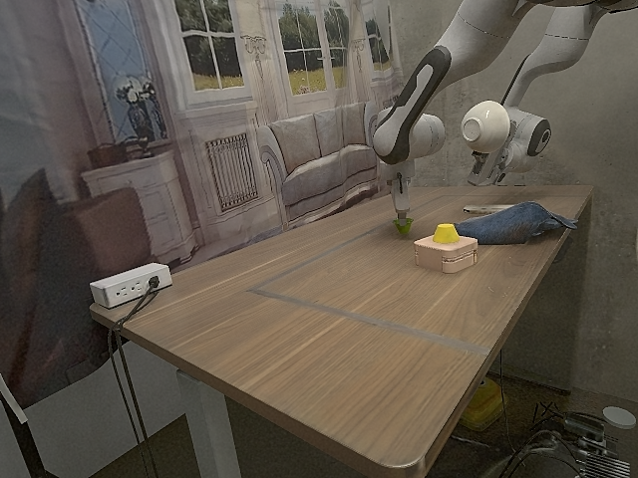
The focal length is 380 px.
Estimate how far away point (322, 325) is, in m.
0.593
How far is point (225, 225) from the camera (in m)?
1.044
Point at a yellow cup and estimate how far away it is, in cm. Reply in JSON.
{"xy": [441, 233], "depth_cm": 75.9}
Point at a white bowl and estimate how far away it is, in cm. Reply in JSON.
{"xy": [492, 133], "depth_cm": 99.3}
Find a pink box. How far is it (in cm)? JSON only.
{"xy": [438, 254], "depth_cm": 73.8}
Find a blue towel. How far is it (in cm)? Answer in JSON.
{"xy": [508, 226], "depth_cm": 83.9}
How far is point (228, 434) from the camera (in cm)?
61.9
